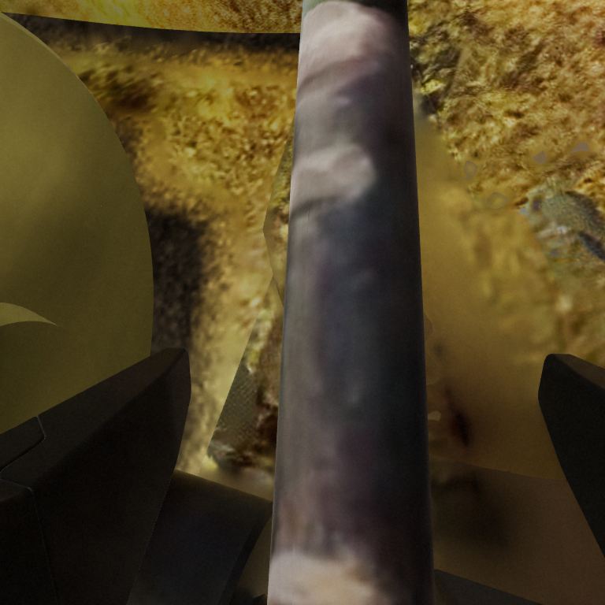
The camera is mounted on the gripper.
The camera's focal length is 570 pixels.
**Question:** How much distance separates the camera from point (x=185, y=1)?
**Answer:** around 35.7 cm

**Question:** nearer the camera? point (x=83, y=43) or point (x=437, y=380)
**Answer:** point (x=437, y=380)

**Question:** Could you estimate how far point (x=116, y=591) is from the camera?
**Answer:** around 8.0 cm

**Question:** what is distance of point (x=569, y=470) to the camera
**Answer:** around 9.7 cm

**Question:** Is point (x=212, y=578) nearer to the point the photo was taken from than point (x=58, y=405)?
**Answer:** no

